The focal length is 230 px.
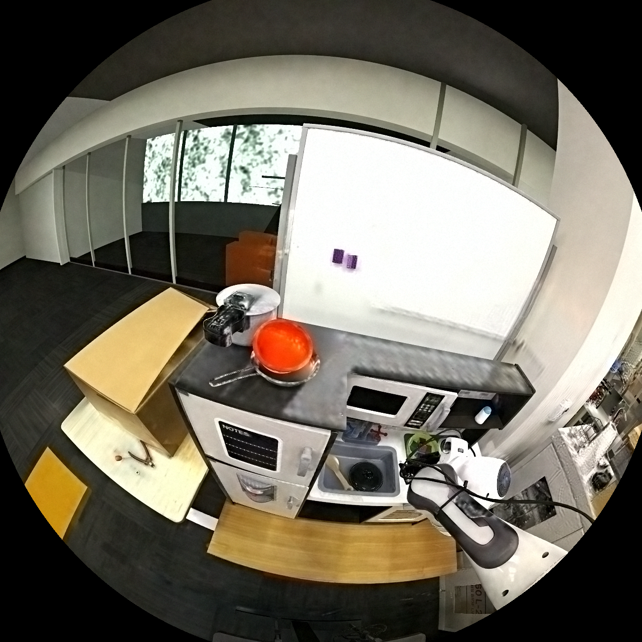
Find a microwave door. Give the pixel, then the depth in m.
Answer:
[410, 408], 0.496 m

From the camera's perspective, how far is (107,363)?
1.804 feet

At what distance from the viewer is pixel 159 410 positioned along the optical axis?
56.0 centimetres

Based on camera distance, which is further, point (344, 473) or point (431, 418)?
point (344, 473)

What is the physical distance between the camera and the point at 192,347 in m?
0.73

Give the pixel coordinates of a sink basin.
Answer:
(350,458)

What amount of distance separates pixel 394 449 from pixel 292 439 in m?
0.50

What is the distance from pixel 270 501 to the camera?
63.1 centimetres

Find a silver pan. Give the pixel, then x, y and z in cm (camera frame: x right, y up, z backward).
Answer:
(276, 378), at (-8.0, -10.5, -40.8)

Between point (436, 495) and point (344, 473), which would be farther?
point (344, 473)

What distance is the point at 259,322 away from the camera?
1.451 ft

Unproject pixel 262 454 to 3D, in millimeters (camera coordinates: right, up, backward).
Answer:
(-121, -272, -415)

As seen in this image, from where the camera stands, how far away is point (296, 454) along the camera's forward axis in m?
0.39

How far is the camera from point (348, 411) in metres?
0.54

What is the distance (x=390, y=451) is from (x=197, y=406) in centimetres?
62.4

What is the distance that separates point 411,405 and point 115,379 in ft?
2.80

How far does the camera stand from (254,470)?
1.571 ft

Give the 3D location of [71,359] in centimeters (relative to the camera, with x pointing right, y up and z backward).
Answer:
(-91.4, -14.2, -49.4)

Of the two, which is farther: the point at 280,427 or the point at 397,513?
the point at 397,513

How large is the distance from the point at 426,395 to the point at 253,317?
40.4 centimetres

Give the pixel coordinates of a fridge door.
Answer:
[286,445]
